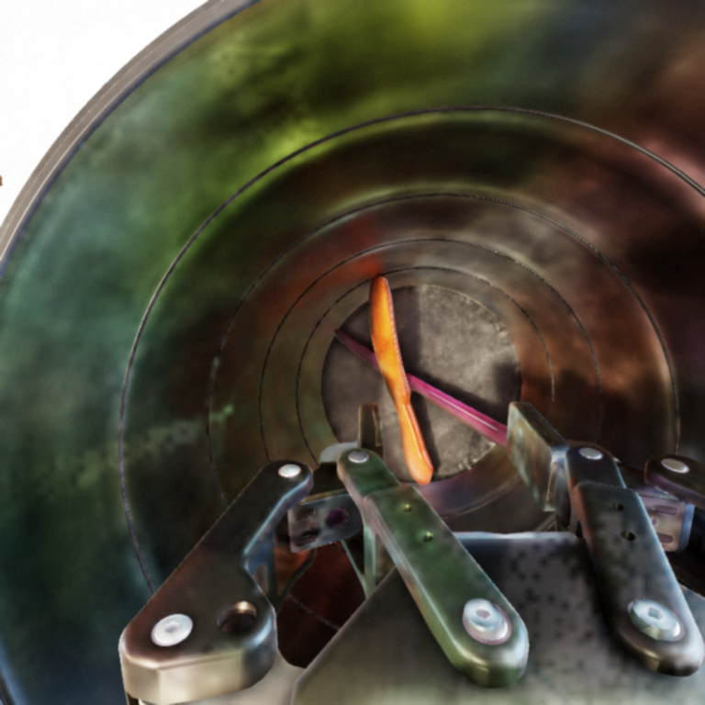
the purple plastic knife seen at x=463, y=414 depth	32 cm
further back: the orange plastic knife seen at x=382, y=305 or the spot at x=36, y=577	the orange plastic knife seen at x=382, y=305
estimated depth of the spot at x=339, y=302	32 cm
